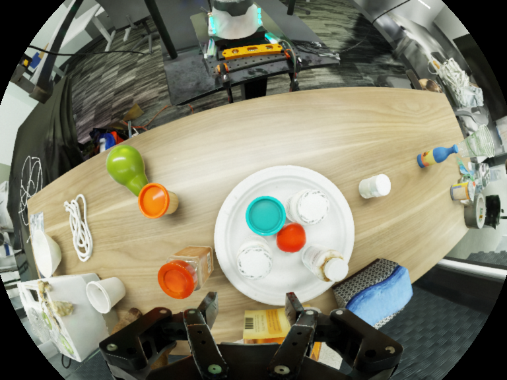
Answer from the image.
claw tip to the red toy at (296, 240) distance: 11.2 centimetres
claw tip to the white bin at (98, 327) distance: 33.1 centimetres
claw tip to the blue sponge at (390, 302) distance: 22.2 centimetres
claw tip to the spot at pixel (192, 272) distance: 7.2 centimetres
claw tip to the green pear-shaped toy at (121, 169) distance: 25.4 centimetres
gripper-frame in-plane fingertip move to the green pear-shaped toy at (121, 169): left: 20.1 centimetres; up: 13.8 centimetres
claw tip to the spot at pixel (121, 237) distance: 28.1 centimetres
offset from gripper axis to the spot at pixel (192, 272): left: 6.3 centimetres; up: 1.2 centimetres
